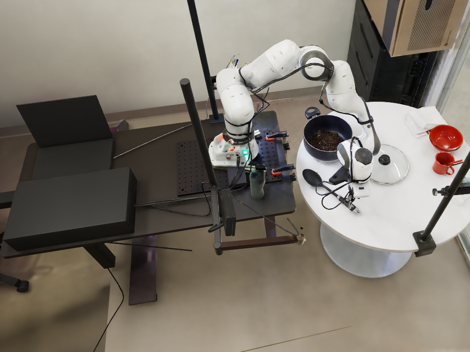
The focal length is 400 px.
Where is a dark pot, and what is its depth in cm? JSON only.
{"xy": [340, 125], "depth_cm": 209.6}
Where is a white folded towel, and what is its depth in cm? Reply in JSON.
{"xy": [422, 120], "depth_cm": 212.0}
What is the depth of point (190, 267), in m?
2.479
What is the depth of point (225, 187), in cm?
176.2
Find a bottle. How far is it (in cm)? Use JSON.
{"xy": [257, 186], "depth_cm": 165.3}
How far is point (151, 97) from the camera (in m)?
3.058
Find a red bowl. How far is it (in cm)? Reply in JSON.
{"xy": [443, 134], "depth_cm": 208.9}
